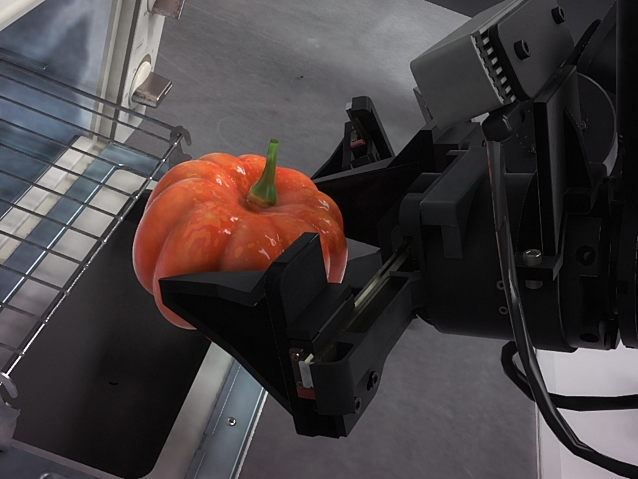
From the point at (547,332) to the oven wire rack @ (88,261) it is 254 mm.
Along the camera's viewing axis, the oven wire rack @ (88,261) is 438 mm out.
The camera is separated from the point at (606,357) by 633 mm.
